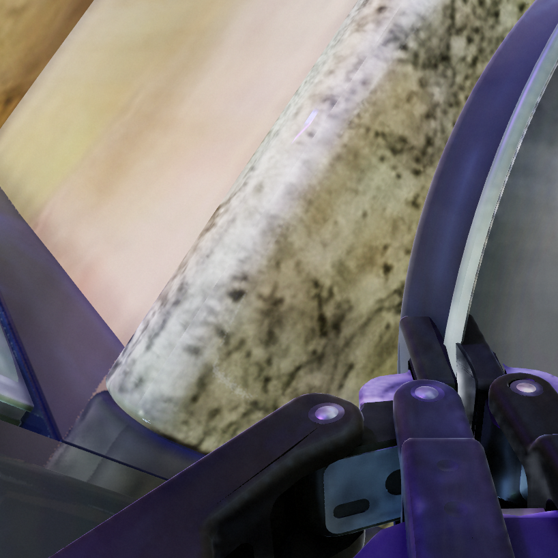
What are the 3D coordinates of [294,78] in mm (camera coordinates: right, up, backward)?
(8, 107, -362)

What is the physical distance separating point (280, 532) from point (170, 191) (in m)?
0.307

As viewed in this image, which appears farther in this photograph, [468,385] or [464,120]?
[464,120]

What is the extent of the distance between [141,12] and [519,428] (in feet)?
2.239

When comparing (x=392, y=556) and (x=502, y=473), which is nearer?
(x=392, y=556)

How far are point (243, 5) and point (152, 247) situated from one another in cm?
20.6

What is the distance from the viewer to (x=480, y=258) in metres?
0.147

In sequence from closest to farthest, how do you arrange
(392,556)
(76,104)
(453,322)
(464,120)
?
(392,556) < (453,322) < (464,120) < (76,104)

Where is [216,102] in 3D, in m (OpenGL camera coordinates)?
(-0.039, 0.110, -0.424)

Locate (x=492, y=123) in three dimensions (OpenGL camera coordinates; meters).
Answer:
(0.049, 0.036, -0.154)

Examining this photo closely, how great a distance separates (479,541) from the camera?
81mm

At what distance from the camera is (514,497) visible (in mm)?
125

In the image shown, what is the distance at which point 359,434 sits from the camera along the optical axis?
0.384 ft

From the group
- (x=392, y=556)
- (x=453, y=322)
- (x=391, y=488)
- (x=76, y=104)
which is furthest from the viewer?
(x=76, y=104)

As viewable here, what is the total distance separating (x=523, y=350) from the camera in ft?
0.766

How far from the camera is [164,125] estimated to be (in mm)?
472

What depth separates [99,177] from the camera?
51.8 cm

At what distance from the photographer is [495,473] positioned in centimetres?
12.6

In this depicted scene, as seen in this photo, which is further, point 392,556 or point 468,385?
point 468,385

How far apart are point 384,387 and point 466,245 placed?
3.5cm

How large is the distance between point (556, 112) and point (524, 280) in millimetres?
55

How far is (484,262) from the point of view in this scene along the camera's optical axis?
0.209 m

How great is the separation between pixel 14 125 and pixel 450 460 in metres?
0.886
